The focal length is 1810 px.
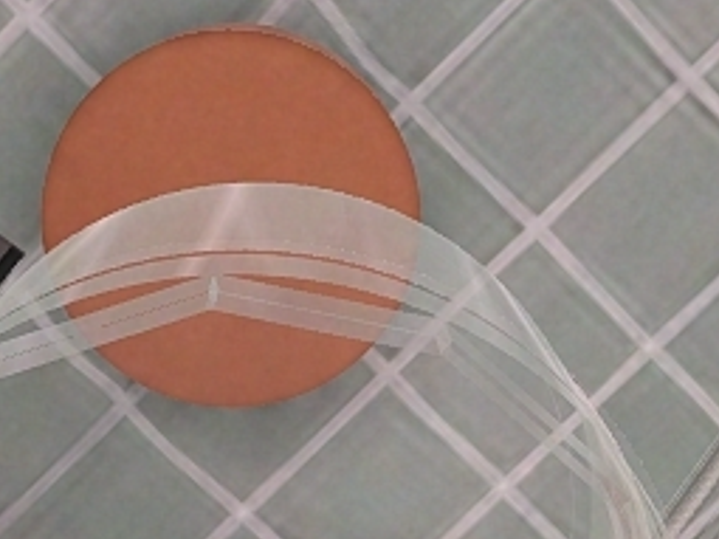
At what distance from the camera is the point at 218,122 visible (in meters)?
0.357

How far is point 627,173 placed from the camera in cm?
41.1

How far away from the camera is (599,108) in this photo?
40.9 cm

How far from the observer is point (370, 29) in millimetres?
404

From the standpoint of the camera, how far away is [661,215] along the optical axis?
1.356 ft

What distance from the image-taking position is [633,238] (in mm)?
414

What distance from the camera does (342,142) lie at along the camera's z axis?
14.12 inches

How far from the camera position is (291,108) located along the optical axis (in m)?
0.357

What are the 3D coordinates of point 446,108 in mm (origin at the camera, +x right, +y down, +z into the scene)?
(19, -36, 407)

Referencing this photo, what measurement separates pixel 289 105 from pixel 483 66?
0.214 feet

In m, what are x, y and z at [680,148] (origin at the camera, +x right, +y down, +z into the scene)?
(0.072, -0.027, 0.411)

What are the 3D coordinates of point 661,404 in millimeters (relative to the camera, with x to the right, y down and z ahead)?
(70, 31, 421)

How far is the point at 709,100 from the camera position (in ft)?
1.343
